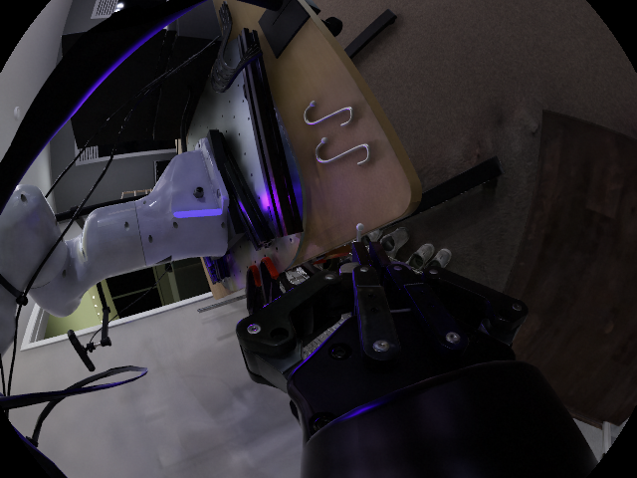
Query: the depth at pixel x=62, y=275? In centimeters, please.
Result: Around 22.6 cm.
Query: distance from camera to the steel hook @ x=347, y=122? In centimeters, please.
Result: Around 21.7 cm.
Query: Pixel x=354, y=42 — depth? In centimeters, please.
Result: Around 105.6 cm.
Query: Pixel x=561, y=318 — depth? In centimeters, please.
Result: Around 65.0 cm.
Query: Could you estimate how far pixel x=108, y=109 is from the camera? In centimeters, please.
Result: Around 39.0 cm.
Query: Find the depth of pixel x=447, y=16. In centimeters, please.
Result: Around 71.0 cm.
